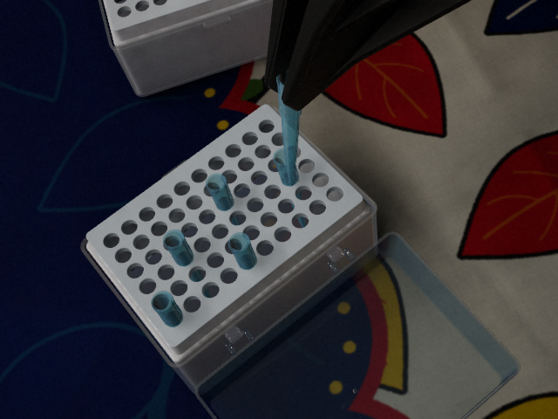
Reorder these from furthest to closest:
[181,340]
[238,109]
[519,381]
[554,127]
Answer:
[238,109], [554,127], [519,381], [181,340]

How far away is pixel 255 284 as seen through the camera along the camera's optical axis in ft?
1.312

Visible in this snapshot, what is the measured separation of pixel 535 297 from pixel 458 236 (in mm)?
50

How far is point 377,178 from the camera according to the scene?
48.7cm

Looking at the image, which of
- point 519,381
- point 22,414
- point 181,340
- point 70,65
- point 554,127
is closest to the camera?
point 181,340

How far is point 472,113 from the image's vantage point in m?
0.498

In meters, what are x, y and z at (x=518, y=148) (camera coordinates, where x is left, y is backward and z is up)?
(-0.130, -0.482, 0.033)

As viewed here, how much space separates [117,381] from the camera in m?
0.451

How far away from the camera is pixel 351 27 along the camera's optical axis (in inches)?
12.09

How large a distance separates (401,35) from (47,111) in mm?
295

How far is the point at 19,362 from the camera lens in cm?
46.4

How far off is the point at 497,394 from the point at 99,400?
195 mm

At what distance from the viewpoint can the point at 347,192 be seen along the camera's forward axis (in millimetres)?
416

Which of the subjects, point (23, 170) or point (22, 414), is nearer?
point (22, 414)

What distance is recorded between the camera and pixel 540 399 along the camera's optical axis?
1.363ft

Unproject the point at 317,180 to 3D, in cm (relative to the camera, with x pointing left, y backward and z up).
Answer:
(-2.0, -46.8, 1.5)

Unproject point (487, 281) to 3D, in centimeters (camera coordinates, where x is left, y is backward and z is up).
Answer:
(-10.5, -44.8, -3.6)

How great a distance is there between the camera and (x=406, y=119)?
1.649 ft

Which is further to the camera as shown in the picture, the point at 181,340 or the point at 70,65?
the point at 70,65

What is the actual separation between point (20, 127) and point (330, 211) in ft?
0.747

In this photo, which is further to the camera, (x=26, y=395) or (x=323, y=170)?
(x=26, y=395)

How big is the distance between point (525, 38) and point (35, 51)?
0.996ft

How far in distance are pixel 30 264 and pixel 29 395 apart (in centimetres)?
7.5
